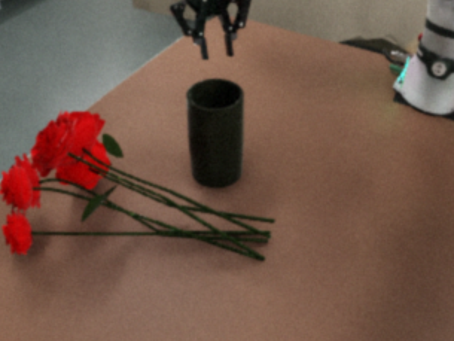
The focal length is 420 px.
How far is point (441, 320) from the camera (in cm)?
52.8
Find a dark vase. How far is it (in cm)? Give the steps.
Location: (222, 166)
Endpoints: (215, 78), (215, 187)
Apparent size = 187 - 78 = 109 px
True size ~ 18.4 cm
Depth = focal length * true size / apparent size = 420 * 18.4 / 109 = 70.9 cm
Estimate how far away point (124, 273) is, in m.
0.581
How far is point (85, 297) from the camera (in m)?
0.542
